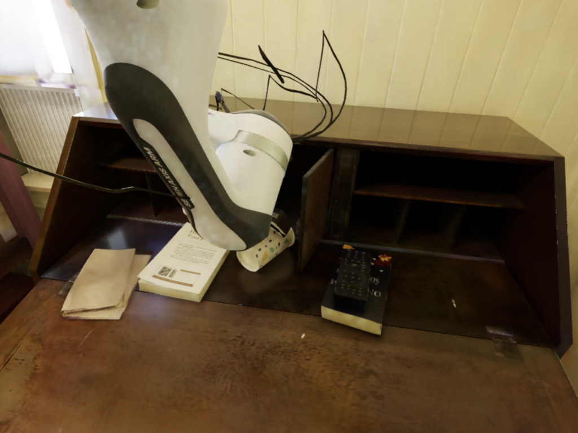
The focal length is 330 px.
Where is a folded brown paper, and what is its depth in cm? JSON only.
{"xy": [103, 277], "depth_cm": 65.5}
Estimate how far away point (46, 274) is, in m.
0.666
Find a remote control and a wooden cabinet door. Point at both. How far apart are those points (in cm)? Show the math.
Remote control: pixel (349, 287), depth: about 59.1 cm
Wooden cabinet door: pixel (314, 205), depth: about 65.2 cm
Difference across the image: about 16.0 cm
Depth difference = 65.2 - 59.1 = 6.1 cm
Total distance = sqrt(difference across the image^2 + depth difference^2) = sqrt(16.0^2 + 6.1^2) = 17.1 cm
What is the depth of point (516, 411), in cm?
48.7
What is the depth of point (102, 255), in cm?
70.1
